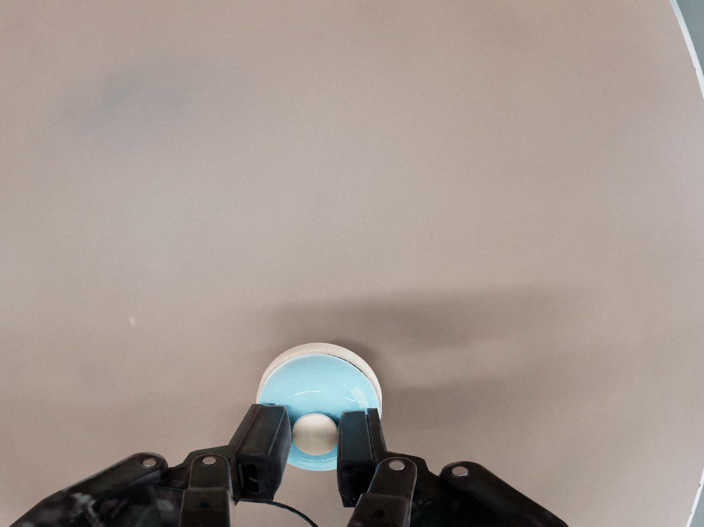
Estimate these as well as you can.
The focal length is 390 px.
(1) Is the surface at column 272, row 376 located more distant from the camera compared to the surface at column 54, row 172? Write 1 for yes and 0 for no.
Solution: 0
(2) Find the distance between the surface at column 254, row 57 and the camera. I need it in inches.
Solution: roughly 8.7 in
(3) What's the camera's distance to the surface at column 507, row 511? I need it in inches.
Solution: roughly 3.1 in
(4) Is the surface at column 437, row 298 out past 20 in from the camera? Write 1 for yes and 0 for no.
Solution: 0
(5) If I'm looking through this camera, how far away is the surface at column 206, row 402? I need it in inches.
Solution: roughly 8.8 in
